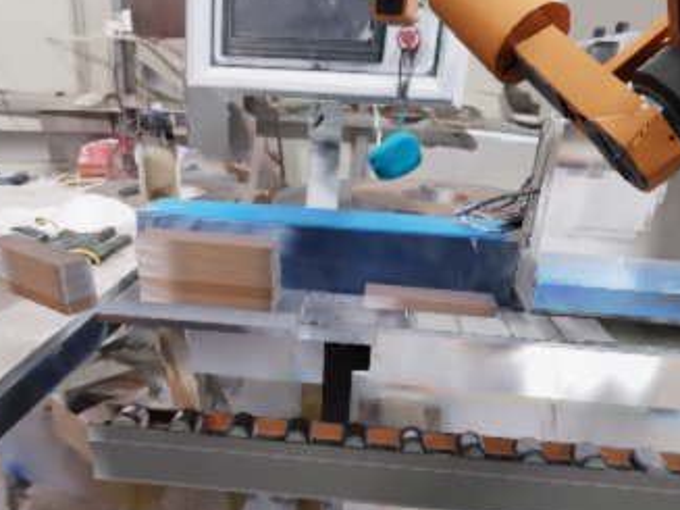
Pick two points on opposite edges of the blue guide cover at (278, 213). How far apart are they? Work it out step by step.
True size ≈ 47.6 cm
Edge pixels: (145, 204), (469, 227)
Apparent size = √((469 − 145)² + (227 − 204)²) = 325 px
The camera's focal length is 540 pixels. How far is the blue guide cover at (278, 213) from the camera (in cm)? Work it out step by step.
Distance = focal length × true size ÷ apparent size = 540 × 47.6 ÷ 325 = 79.1 cm
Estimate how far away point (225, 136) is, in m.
2.275
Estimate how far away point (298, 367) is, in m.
0.707
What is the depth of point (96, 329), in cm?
84.7
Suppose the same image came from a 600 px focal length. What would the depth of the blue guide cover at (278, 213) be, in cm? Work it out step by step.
Distance = focal length × true size ÷ apparent size = 600 × 47.6 ÷ 325 = 87.9 cm
